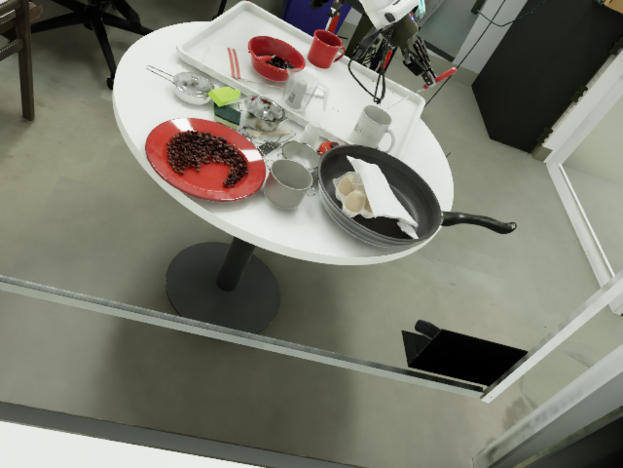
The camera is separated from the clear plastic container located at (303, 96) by 4.8 ft.
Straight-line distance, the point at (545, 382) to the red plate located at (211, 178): 5.5 ft.
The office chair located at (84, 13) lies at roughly 8.2 ft from the camera.
